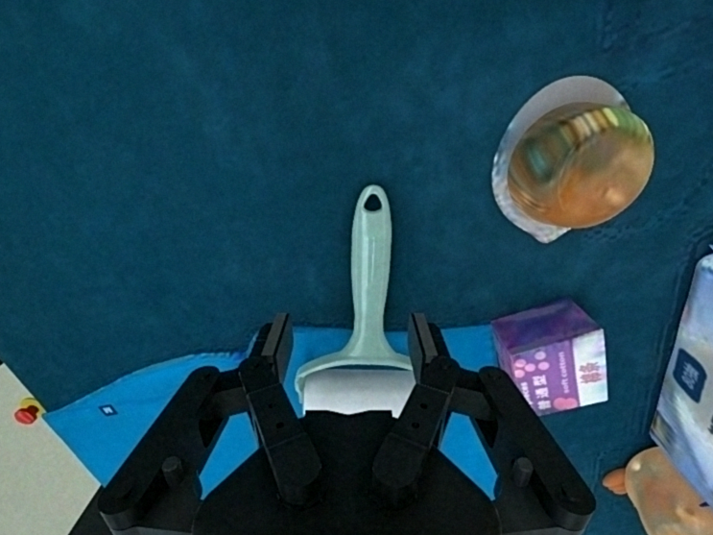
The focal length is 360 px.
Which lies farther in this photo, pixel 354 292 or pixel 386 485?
pixel 354 292

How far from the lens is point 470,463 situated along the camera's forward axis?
1.187ft

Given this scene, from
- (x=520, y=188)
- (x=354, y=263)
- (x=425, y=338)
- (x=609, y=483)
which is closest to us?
(x=425, y=338)

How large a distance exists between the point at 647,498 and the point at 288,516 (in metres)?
0.405

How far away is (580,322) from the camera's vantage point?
0.839 feet

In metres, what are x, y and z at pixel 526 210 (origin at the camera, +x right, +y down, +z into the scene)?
(0.112, -0.036, 0.237)

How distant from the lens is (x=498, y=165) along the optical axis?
24.2 cm

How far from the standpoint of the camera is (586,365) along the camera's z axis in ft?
0.834

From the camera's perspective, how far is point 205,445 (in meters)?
0.131

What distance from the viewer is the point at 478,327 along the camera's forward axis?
29.4 cm

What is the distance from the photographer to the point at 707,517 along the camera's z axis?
0.283m

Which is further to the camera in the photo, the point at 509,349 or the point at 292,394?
the point at 292,394

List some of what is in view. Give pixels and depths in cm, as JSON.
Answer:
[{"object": "lint roller", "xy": [334, 396], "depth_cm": 27.5}, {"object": "round container", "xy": [548, 162], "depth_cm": 20.4}, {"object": "small purple box", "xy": [559, 379], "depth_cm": 26.0}]

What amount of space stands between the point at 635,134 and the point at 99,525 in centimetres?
86.8

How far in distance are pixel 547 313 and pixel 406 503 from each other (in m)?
0.230

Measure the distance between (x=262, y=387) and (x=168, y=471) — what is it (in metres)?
0.039

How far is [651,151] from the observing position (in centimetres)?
19.7

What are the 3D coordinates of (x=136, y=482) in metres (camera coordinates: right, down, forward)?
(-0.062, 0.061, 0.097)
